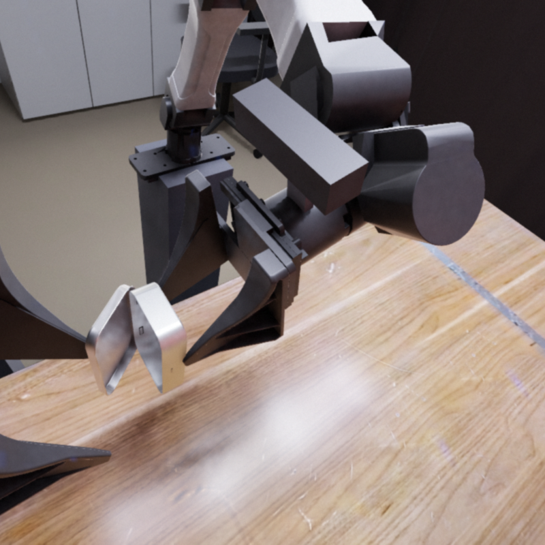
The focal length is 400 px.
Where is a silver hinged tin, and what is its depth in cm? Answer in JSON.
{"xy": [126, 315], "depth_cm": 32.9}
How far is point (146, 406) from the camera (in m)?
0.452
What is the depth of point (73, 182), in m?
1.993
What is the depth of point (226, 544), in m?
0.377
